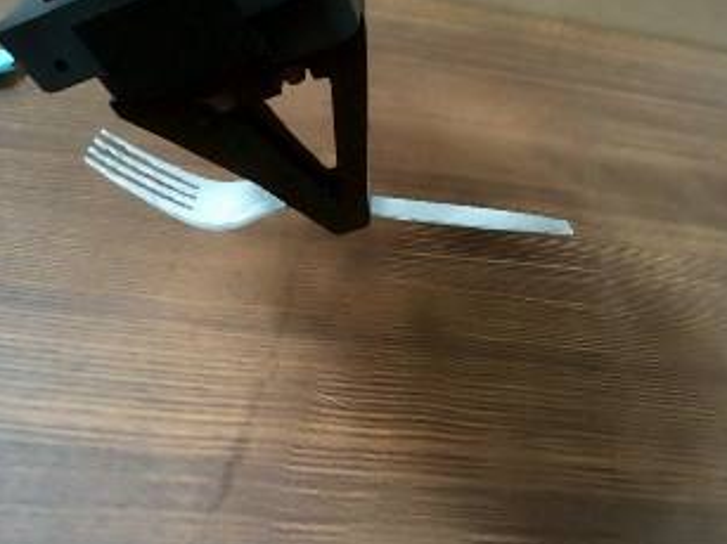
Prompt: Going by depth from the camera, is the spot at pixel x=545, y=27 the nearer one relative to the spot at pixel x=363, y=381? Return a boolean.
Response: False

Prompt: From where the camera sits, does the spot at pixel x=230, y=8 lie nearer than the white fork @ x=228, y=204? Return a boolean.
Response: True

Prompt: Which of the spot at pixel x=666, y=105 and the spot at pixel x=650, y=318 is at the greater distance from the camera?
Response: The spot at pixel x=666, y=105

